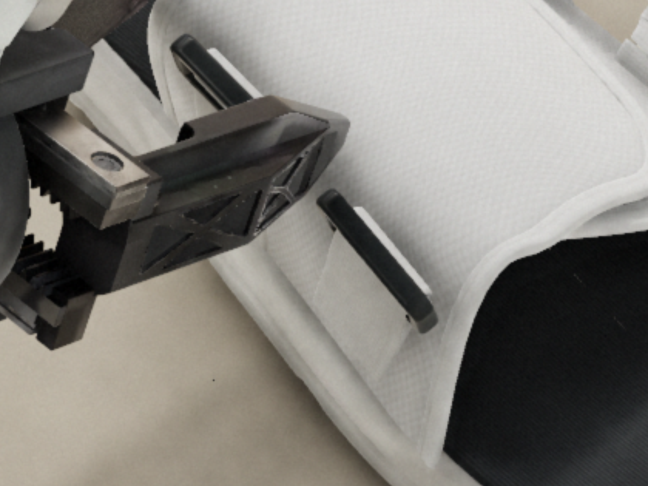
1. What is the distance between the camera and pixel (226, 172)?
Around 984 millimetres.
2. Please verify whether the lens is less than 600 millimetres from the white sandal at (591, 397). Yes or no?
No
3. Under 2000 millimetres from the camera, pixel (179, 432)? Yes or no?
Yes
